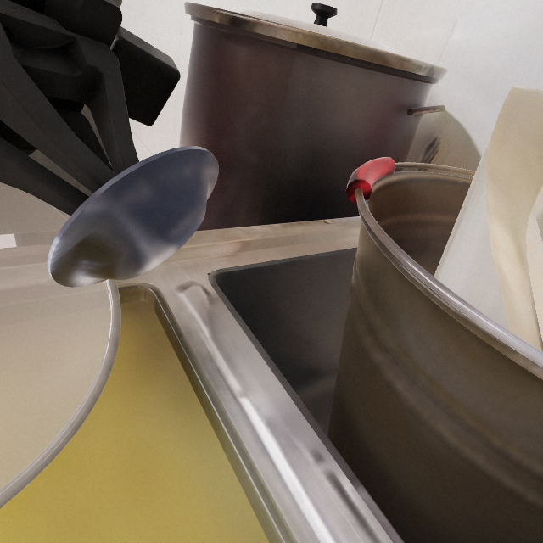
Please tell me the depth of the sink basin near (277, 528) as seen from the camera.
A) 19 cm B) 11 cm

A

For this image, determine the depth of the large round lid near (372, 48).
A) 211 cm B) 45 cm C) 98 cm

B

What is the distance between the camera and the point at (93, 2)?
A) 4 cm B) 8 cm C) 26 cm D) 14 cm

D

